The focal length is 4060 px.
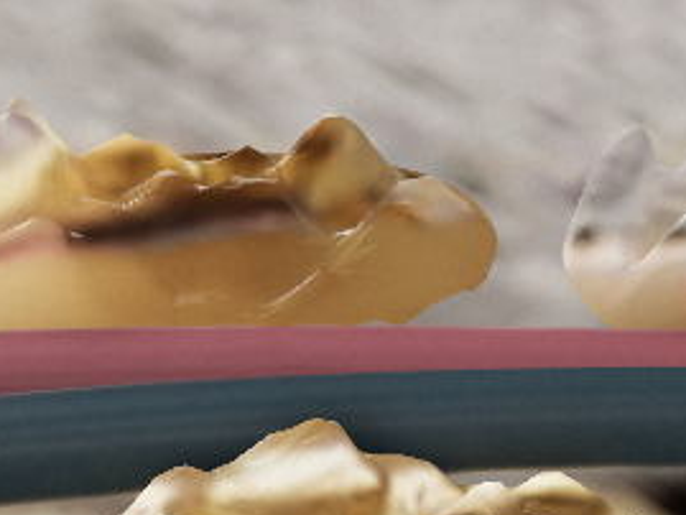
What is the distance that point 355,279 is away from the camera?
54.2 centimetres

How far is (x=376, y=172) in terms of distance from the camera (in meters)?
0.56

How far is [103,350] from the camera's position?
52.2cm

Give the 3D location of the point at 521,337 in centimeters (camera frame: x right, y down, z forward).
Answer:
(2.3, 1.0, 53.0)

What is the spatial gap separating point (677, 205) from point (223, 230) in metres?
0.06

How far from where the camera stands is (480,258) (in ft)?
1.82

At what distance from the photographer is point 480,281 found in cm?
55.6

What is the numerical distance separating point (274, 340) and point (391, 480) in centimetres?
2.5

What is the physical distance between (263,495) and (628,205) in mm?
71

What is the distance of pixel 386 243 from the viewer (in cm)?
54.2

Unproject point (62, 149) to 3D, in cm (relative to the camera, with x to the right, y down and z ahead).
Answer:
(-3.8, -1.5, 55.2)

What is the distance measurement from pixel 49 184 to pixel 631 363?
0.264ft

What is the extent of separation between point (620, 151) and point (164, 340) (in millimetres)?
68

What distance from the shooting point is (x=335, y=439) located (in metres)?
0.50

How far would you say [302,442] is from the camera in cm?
50.5

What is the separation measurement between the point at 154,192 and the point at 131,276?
0.01 meters

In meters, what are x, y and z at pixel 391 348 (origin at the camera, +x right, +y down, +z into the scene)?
(0.006, 0.012, 0.527)

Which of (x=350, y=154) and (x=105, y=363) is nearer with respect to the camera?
(x=105, y=363)

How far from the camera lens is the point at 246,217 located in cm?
54.2
